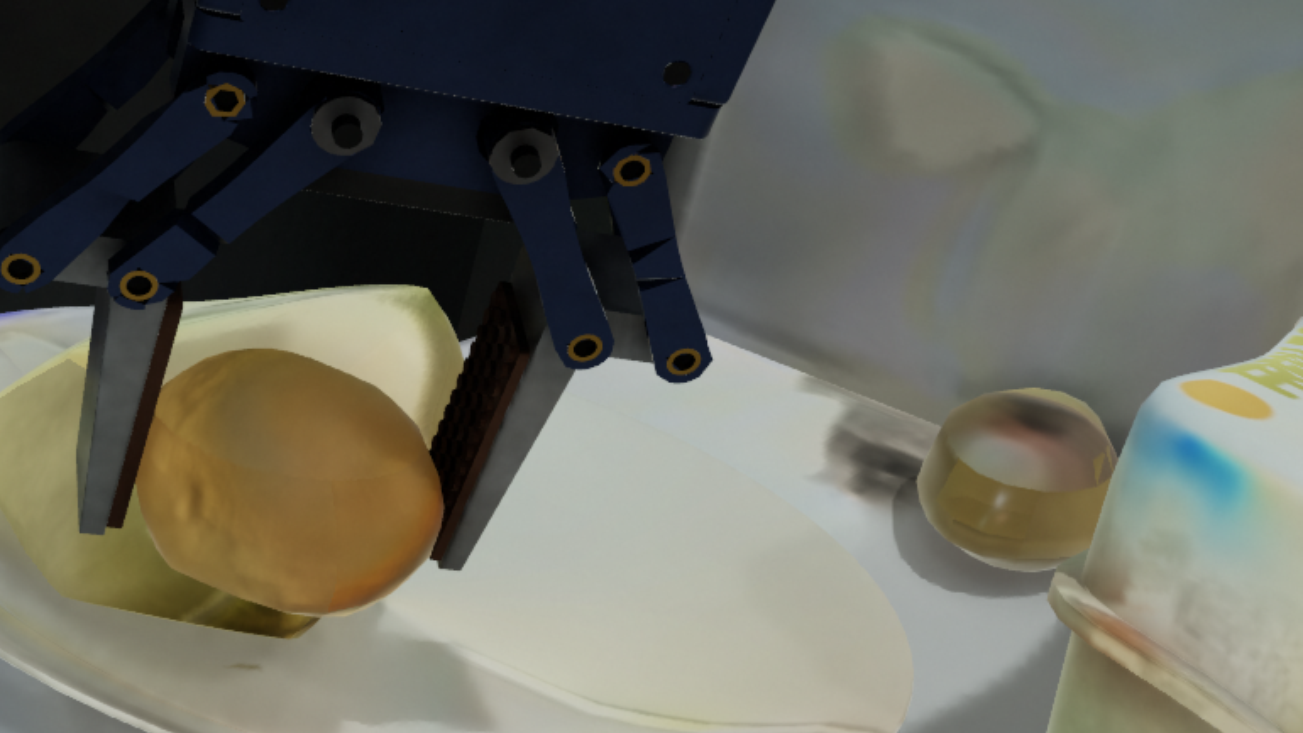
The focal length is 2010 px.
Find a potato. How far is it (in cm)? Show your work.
Position in the image: (251, 468)
Endpoints: (255, 602), (330, 365)
Apparent size = √((330 - 255)² + (602 - 365)²) = 249 px
Physical size ≈ 4.6 cm
Depth = focal length × physical size / apparent size = 2010 × 4.6 / 249 = 37.1 cm
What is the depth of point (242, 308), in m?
0.45
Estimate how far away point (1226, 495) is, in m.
0.36
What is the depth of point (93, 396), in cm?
34.3
